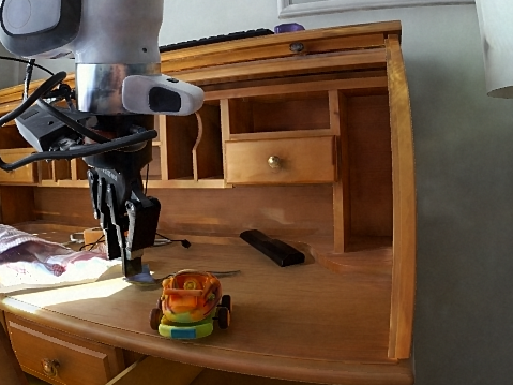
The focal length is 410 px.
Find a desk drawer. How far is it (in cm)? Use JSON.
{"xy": [304, 151], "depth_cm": 71.9}
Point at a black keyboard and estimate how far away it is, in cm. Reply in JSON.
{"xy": [210, 41], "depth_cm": 75.8}
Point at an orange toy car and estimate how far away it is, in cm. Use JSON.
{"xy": [190, 304], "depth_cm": 43.5}
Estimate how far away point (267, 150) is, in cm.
74.2
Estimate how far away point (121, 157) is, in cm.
37.4
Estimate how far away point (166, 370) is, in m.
0.532
